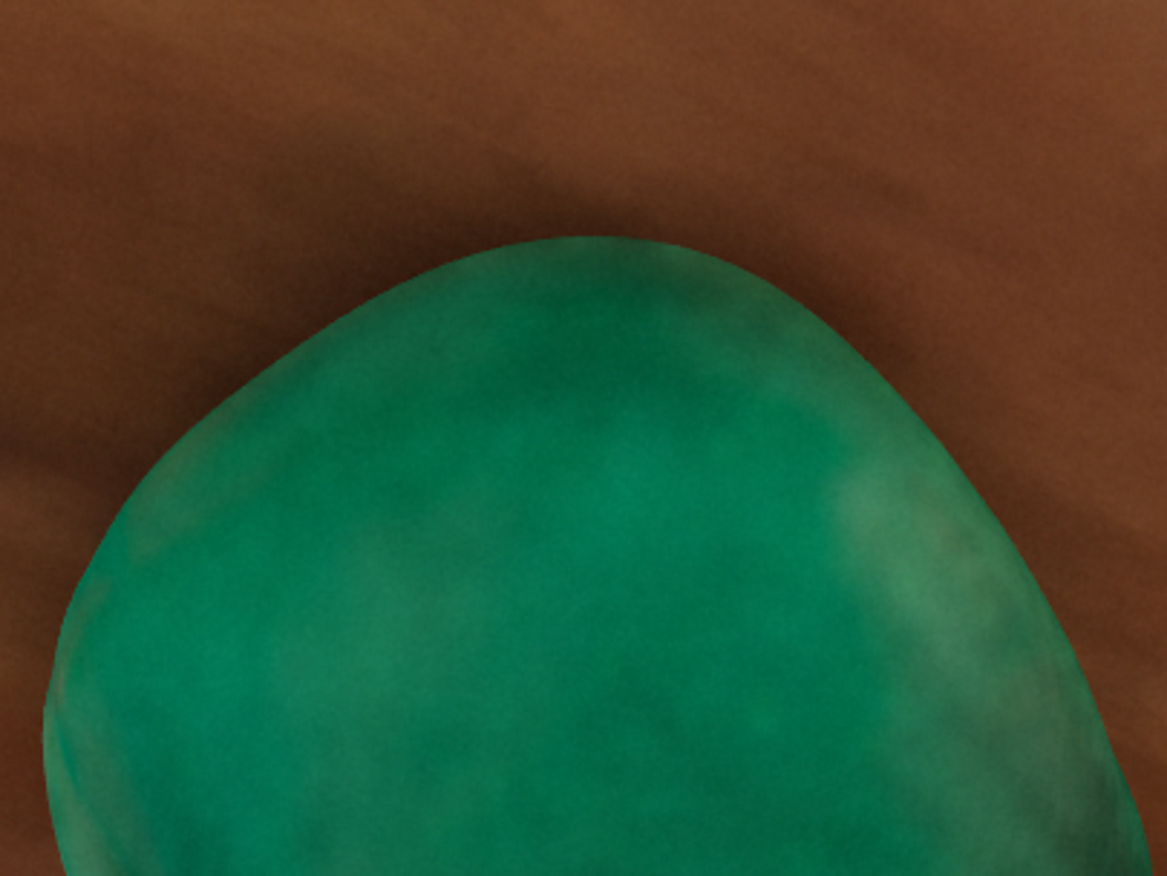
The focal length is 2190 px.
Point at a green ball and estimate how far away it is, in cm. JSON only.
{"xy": [416, 854], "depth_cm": 10.7}
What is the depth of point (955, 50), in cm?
14.7
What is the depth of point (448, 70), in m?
0.148
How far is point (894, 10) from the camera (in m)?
0.146
